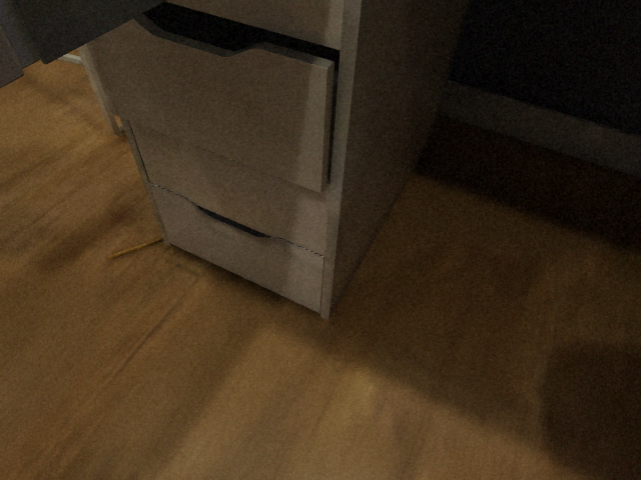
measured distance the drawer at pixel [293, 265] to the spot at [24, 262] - 52.9 cm
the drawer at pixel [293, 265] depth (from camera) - 70.2 cm
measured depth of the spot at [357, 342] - 75.4 cm
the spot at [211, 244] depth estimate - 78.3 cm
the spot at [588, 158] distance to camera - 110.5 cm
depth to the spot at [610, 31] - 92.4 cm
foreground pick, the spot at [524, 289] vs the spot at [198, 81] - the spot at [198, 81]
